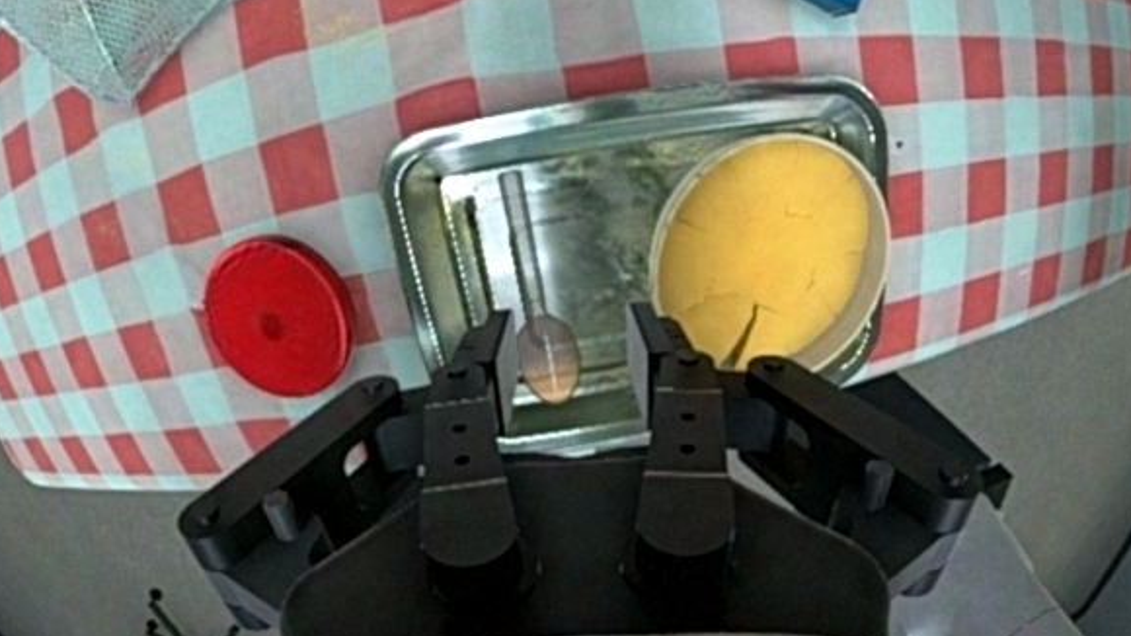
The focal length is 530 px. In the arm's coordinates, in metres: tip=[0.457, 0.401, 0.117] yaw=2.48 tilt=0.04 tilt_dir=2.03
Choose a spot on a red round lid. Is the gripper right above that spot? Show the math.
Red round lid: at (299, 338)
Spot straight below the gripper: (558, 240)
Error right in the picture ~ -0.147 m
Error up in the picture ~ -0.041 m
Picture right, in the arm's axes = (cos(yaw), sin(yaw)) = (cos(2.48), sin(2.48)) = (-0.789, 0.614)
Picture up, in the arm's axes = (-sin(yaw), cos(yaw)) = (-0.614, -0.789)
Move = error right * picture right + error up * picture up = -0.147 * (-0.789, 0.614) + (-0.041) * (-0.614, -0.789) = (0.141, -0.058) m
New position = tip + move = (0.457, 0.401) + (0.141, -0.058) = (0.598, 0.343) m
Distance to move = sqrt(0.141**2 + (-0.058)**2) = 0.152 m
Lined up (within 0.02 m)? 0.152 >= 0.02, so no
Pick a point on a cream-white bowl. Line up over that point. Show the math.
Cream-white bowl: at (874, 285)
Spot straight below the gripper: (558, 240)
Error right in the picture ~ 0.148 m
Error up in the picture ~ -0.017 m
Picture right, in the arm's axes = (cos(yaw), sin(yaw)) = (cos(2.48), sin(2.48)) = (-0.789, 0.614)
Picture up, in the arm's axes = (-sin(yaw), cos(yaw)) = (-0.614, -0.789)
Move = error right * picture right + error up * picture up = 0.148 * (-0.789, 0.614) + (-0.017) * (-0.614, -0.789) = (-0.106, 0.104) m
New position = tip + move = (0.457, 0.401) + (-0.106, 0.104) = (0.351, 0.505) m
Distance to move = sqrt((-0.106)**2 + 0.104**2) = 0.148 m
Already lined up (within 0.02 m)? 0.148 >= 0.02, so no
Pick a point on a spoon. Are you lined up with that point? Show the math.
Spoon: at (537, 336)
Spot straight below the gripper: (558, 240)
Error right in the picture ~ -0.016 m
Error up in the picture ~ -0.051 m
Picture right, in the arm's axes = (cos(yaw), sin(yaw)) = (cos(2.48), sin(2.48)) = (-0.789, 0.614)
Picture up, in the arm's axes = (-sin(yaw), cos(yaw)) = (-0.614, -0.789)
Move = error right * picture right + error up * picture up = -0.016 * (-0.789, 0.614) + (-0.051) * (-0.614, -0.789) = (0.044, 0.030) m
New position = tip + move = (0.457, 0.401) + (0.044, 0.030) = (0.501, 0.431) m
Distance to move = sqrt(0.044**2 + 0.030**2) = 0.053 m
Lined up (within 0.02 m)? 0.053 >= 0.02, so no
